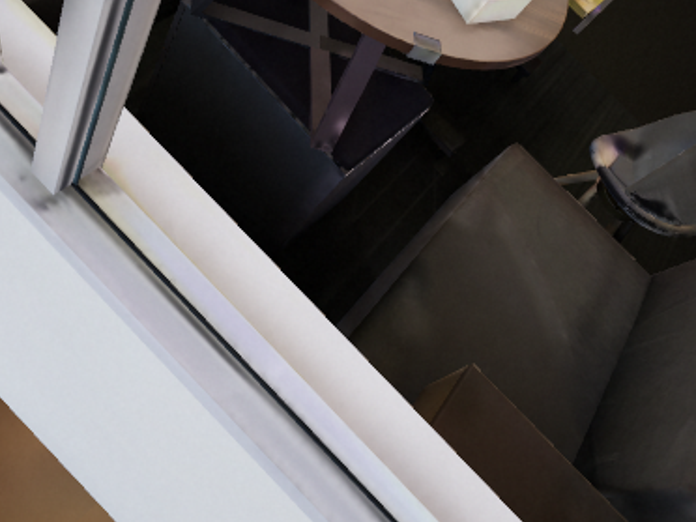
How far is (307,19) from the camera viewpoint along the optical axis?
1.596 m

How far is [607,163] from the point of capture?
7.382ft

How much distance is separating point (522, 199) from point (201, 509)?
4.134ft

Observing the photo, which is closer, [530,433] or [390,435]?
[390,435]

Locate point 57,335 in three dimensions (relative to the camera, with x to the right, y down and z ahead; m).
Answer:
(-0.463, 0.117, 1.097)

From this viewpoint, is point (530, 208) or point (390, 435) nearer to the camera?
point (390, 435)

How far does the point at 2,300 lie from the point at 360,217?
126.2 cm

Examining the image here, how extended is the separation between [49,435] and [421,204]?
4.551 ft

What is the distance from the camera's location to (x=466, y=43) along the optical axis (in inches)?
44.41

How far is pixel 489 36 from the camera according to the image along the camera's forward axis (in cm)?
116.7

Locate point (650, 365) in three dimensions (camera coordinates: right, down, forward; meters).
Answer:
(0.759, 0.259, 1.751)

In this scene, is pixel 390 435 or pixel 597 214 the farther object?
pixel 597 214

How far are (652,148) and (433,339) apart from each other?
1.200 metres

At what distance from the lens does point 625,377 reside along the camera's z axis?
179.1 centimetres

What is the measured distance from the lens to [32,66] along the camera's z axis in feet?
3.197

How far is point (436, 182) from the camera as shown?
8.102 ft

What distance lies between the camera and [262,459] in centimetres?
88.2

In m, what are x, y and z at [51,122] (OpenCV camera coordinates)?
(-0.340, -0.159, 0.768)

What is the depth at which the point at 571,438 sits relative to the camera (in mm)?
1693

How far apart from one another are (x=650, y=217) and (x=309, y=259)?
3.552 feet

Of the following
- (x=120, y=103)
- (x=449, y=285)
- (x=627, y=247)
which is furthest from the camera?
(x=627, y=247)

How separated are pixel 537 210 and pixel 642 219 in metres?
0.415

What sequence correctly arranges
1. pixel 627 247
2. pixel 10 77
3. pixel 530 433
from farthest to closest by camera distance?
pixel 627 247 → pixel 530 433 → pixel 10 77
